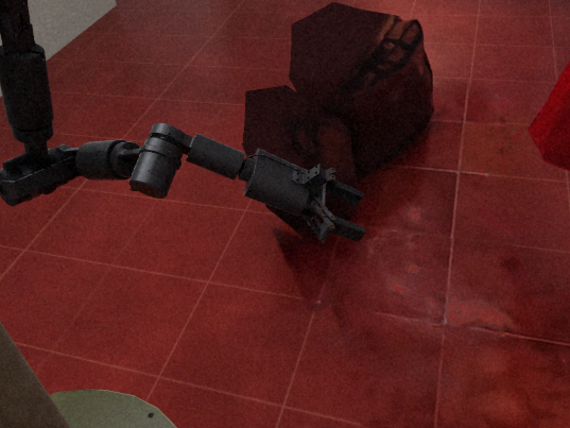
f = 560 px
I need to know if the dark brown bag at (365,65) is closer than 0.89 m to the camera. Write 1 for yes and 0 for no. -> 0
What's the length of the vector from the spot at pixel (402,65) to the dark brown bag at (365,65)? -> About 0.17 m apart.
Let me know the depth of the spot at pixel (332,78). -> Somewhere near 2.13 m.
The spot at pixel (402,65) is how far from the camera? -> I'd say 2.25 m.
